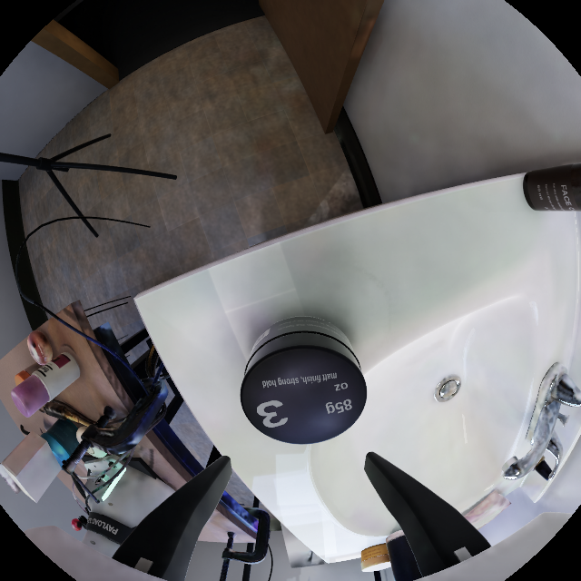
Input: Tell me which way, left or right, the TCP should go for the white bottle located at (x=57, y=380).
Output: Left
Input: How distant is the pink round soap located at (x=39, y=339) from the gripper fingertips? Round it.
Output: 36 centimeters
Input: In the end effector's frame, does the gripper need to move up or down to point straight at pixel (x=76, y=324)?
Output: Up
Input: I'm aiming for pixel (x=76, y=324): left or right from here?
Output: Left
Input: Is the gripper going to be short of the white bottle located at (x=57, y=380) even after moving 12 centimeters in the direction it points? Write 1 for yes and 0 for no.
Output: 0
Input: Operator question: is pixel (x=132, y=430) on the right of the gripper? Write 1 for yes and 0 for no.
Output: 0
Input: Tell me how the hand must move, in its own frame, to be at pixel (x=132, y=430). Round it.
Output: Left by 19 centimeters / down by 5 centimeters / forward by 9 centimeters
